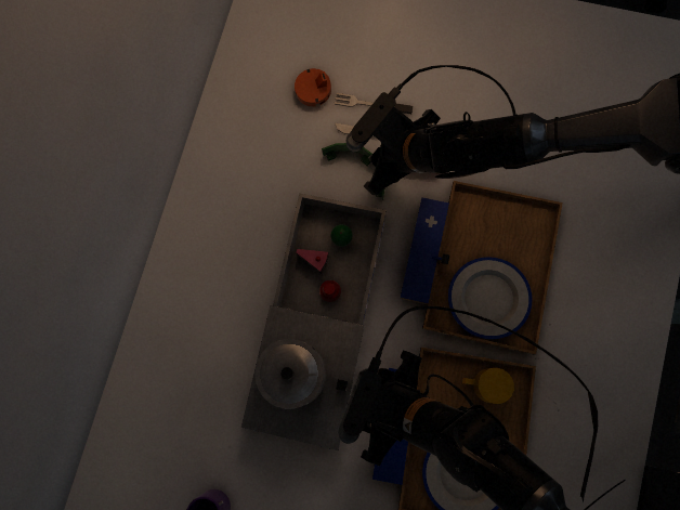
Tell me the distance from the viewpoint to the spot at 538,85. (in mm) Digits only.
1085
If I'm looking through this camera, how far away is the tray seen at 532,245? (in mm) Digits only.
1033
Tell me how much more distant the spot at 675,329 is than the cover seen at 292,381. (in mm) Digits only.
366
In terms of depth, which comes first from the camera: the spot at 39,426 or the spot at 232,153?
spot at 39,426
